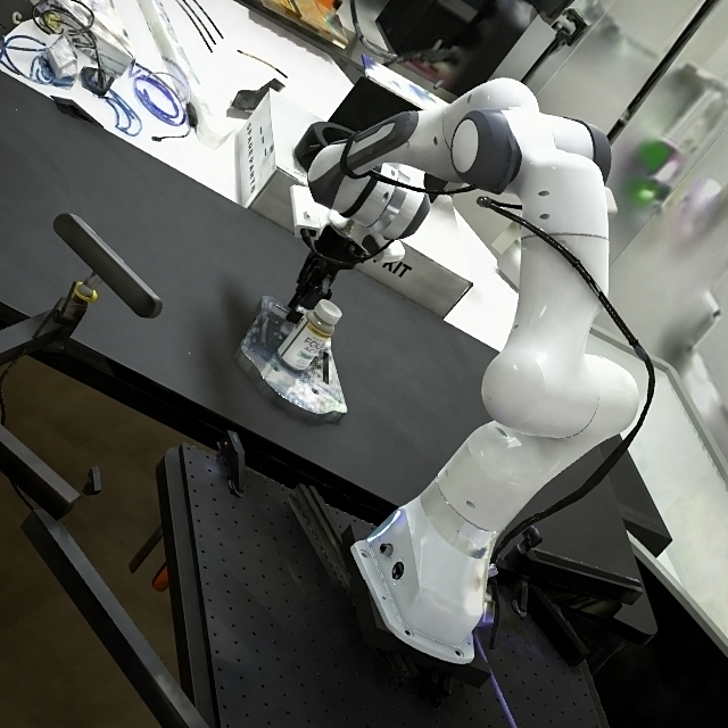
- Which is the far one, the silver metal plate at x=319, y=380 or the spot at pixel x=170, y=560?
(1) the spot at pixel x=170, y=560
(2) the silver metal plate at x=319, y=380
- 2
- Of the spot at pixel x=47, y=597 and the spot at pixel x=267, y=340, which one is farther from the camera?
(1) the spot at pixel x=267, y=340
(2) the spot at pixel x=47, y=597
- 2
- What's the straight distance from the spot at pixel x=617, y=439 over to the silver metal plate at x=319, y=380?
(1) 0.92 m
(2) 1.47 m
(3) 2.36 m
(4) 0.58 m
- 2
